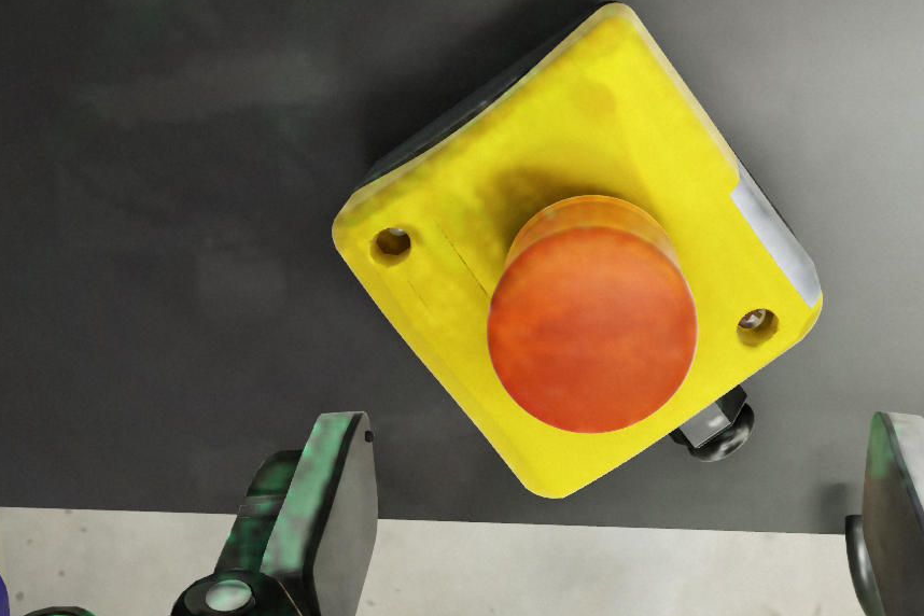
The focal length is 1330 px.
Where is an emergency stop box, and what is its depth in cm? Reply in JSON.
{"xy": [547, 274], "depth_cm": 22.3}
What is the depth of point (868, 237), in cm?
32.5
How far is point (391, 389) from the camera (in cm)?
33.8
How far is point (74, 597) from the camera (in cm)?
120.0
